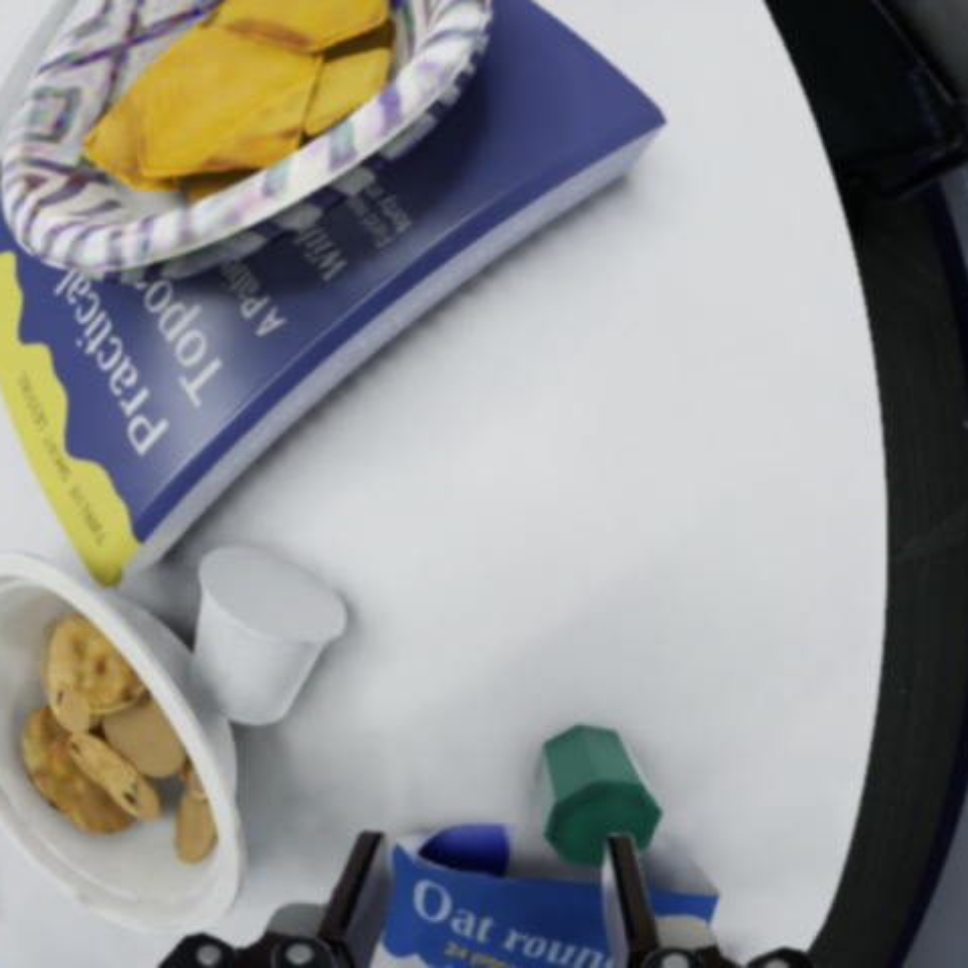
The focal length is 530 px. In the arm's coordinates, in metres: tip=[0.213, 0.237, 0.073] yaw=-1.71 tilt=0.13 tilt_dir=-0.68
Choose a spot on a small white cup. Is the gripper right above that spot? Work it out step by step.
Small white cup: pixel (261, 635)
Going straight down, the gripper lands at: (493, 736)
Error right in the picture ≈ -0.065 m
Error up in the picture ≈ 0.053 m
Picture right, in the arm's axes = (cos(yaw), sin(yaw)) = (cos(-1.71), sin(-1.71)) = (-0.139, -0.990)
Picture up, in the arm's axes = (-sin(yaw), cos(yaw)) = (0.990, -0.139)
Move = error right * picture right + error up * picture up = -0.065 * (-0.139, -0.990) + 0.053 * (0.990, -0.139) = (0.062, 0.057) m
Goal = tip + move = (0.213, 0.237) + (0.062, 0.057) = (0.275, 0.294) m
Length of the move = sqrt(0.062^2 + 0.057^2) = 0.084 m
Lined up (within 0.02 m)? 0.084 >= 0.02, so no
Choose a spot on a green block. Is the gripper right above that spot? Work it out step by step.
Green block: pixel (578, 779)
Going straight down, the gripper lands at: (493, 736)
Error right in the picture ≈ 0.027 m
Error up in the picture ≈ 0.002 m
Picture right, in the arm's axes = (cos(yaw), sin(yaw)) = (cos(-1.71), sin(-1.71)) = (-0.139, -0.990)
Picture up, in the arm's axes = (-sin(yaw), cos(yaw)) = (0.990, -0.139)
Move = error right * picture right + error up * picture up = 0.027 * (-0.139, -0.990) + 0.002 * (0.990, -0.139) = (-0.002, -0.027) m
Goal = tip + move = (0.213, 0.237) + (-0.002, -0.027) = (0.211, 0.210) m
Length of the move = sqrt((-0.002)^2 + (-0.027)^2) = 0.027 m
Lined up (within 0.02 m)? 0.027 >= 0.02, so no
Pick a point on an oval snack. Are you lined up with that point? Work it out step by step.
Oval snack: pixel (136, 791)
Going straight down, the gripper lands at: (493, 736)
Error right in the picture ≈ -0.148 m
Error up in the picture ≈ -0.031 m
Picture right, in the arm's axes = (cos(yaw), sin(yaw)) = (cos(-1.71), sin(-1.71)) = (-0.139, -0.990)
Picture up, in the arm's axes = (-sin(yaw), cos(yaw)) = (0.990, -0.139)
Move = error right * picture right + error up * picture up = -0.148 * (-0.139, -0.990) + (-0.031) * (0.990, -0.139) = (-0.010, 0.151) m
Goal = tip + move = (0.213, 0.237) + (-0.010, 0.151) = (0.203, 0.388) m
Length of the move = sqrt((-0.010)^2 + 0.151^2) = 0.151 m
Lined up (within 0.02 m)? 0.151 >= 0.02, so no
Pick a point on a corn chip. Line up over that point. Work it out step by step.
Corn chip: pixel (247, 91)
Going straight down, the gripper lands at: (493, 736)
Error right in the picture ≈ -0.070 m
Error up in the picture ≈ 0.202 m
Picture right, in the arm's axes = (cos(yaw), sin(yaw)) = (cos(-1.71), sin(-1.71)) = (-0.139, -0.990)
Picture up, in the arm's axes = (-sin(yaw), cos(yaw)) = (0.990, -0.139)
Move = error right * picture right + error up * picture up = -0.070 * (-0.139, -0.990) + 0.202 * (0.990, -0.139) = (0.210, 0.041) m
Goal = tip + move = (0.213, 0.237) + (0.210, 0.041) = (0.423, 0.278) m
Length of the move = sqrt(0.210^2 + 0.041^2) = 0.214 m
Lined up already (within 0.02 m)? 0.214 >= 0.02, so no
